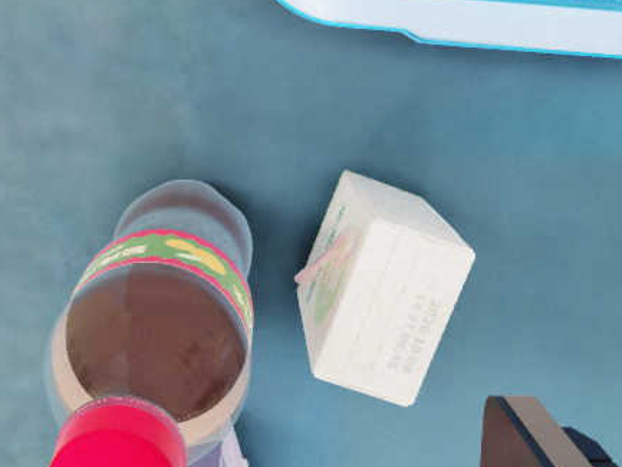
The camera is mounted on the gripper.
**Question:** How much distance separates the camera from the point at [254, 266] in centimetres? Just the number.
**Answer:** 44.1

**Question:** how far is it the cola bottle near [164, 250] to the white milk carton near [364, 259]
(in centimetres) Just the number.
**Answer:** 7.9

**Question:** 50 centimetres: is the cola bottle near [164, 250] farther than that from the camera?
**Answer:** No

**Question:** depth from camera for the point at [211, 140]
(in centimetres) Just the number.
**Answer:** 42.5

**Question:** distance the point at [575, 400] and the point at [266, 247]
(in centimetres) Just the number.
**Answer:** 17.1

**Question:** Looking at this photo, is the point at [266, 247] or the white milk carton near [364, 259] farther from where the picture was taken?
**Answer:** point at [266, 247]

